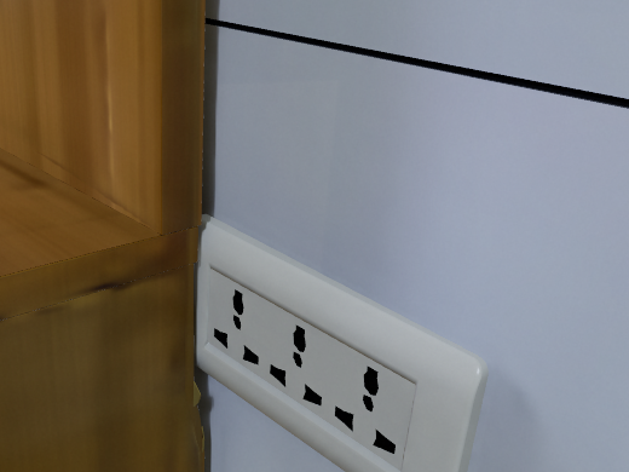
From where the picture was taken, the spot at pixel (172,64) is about 10.7 inches away.
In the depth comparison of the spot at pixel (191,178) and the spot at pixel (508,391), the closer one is the spot at pixel (508,391).
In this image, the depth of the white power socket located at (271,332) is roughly 11.5 inches.
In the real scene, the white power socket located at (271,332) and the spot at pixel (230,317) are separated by 1.0 inches, point to point.
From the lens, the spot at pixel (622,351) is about 7.7 inches away.
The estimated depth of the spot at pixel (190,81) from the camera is 11.1 inches.
